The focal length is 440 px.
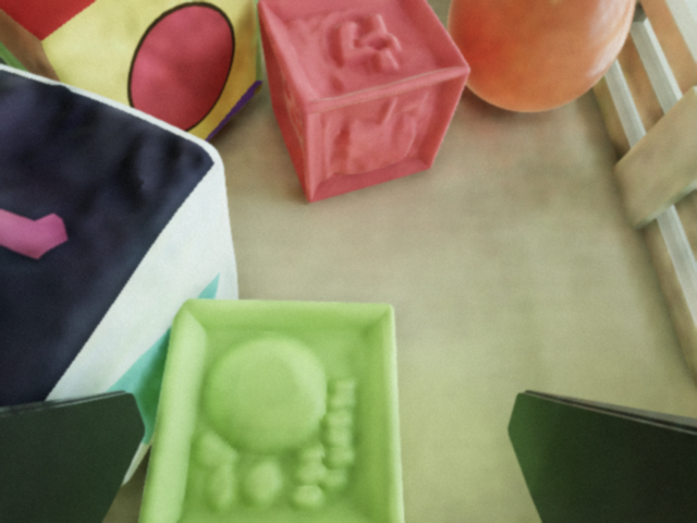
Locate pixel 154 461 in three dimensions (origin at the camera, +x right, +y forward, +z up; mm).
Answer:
(-41, 92, -42)

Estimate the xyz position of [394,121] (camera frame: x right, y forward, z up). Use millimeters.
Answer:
(17, 159, 50)

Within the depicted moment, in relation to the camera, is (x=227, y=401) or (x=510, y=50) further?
(x=510, y=50)

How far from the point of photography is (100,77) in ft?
0.413

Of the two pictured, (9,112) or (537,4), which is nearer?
(9,112)

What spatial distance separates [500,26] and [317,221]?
100 millimetres

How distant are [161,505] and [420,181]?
0.149 meters

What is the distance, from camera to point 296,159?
18.7 cm

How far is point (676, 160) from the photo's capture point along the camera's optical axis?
0.532ft

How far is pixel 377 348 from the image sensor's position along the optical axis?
10.6 centimetres

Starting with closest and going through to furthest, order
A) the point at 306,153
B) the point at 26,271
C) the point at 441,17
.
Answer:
the point at 26,271 < the point at 306,153 < the point at 441,17

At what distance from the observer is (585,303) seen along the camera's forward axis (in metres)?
0.171

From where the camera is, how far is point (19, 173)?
3.58 inches

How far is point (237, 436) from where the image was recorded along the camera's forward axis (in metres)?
0.097

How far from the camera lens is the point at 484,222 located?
18.4 cm

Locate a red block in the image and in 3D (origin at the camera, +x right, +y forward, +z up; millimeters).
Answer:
[343, 57], at (-2, 148, 69)

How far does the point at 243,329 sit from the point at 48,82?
7.2 cm

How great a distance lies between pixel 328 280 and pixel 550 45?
0.386 ft
